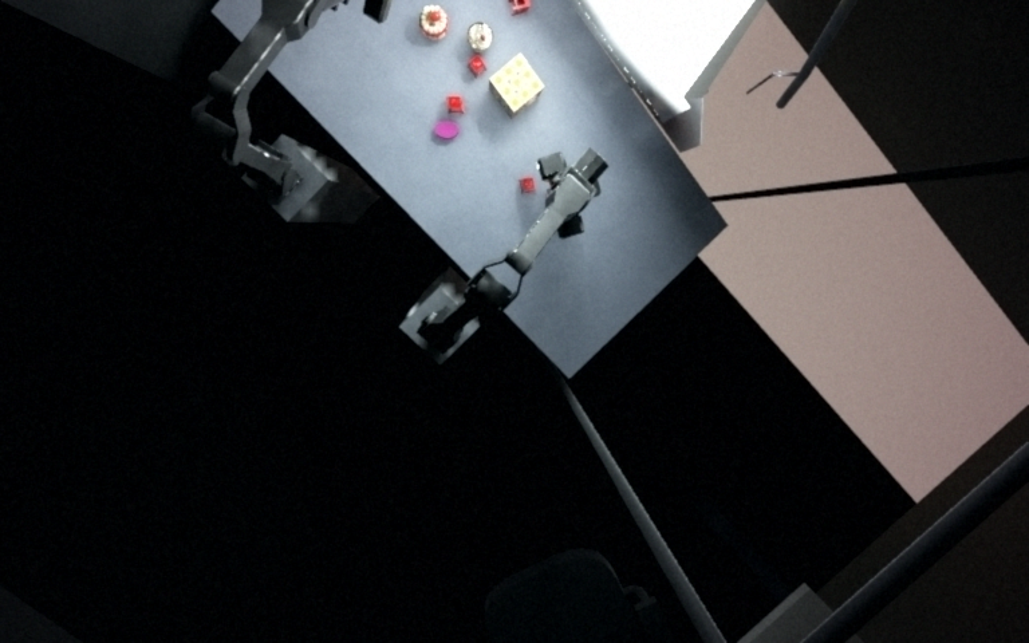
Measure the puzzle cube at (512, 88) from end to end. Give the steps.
True size ≈ 10.8 cm
Opposite edges: (497, 101), (533, 71)
Apparent size = √((533 − 497)² + (101 − 71)²) = 47 px
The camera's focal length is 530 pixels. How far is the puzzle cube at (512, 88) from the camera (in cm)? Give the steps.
Depth = focal length × true size / apparent size = 530 × 10.8 / 47 = 121.8 cm
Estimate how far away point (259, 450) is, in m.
2.123
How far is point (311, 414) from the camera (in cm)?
211.5
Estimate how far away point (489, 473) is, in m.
2.221
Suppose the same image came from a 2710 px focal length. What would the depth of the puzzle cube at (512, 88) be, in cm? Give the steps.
Depth = focal length × true size / apparent size = 2710 × 10.8 / 47 = 622.7 cm
